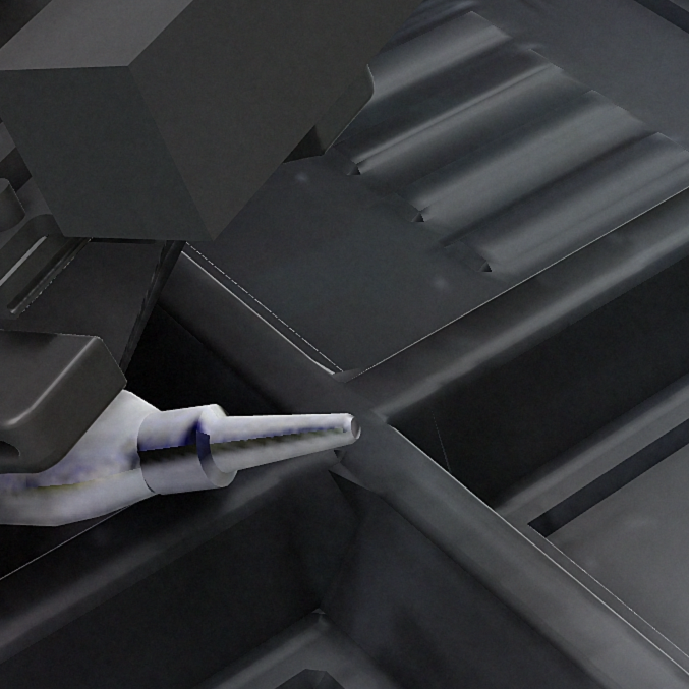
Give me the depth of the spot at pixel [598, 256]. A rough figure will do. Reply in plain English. The spot at pixel [598, 256] appears at a camera distance of 45 cm.
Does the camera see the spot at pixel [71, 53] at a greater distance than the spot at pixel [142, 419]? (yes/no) no
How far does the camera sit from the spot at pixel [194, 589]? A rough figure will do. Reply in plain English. The image puts the spot at pixel [194, 589] at a depth of 39 cm.
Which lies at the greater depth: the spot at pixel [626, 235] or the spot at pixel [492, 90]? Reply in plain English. Between the spot at pixel [626, 235] and the spot at pixel [492, 90], the greater distance from the camera belongs to the spot at pixel [492, 90].
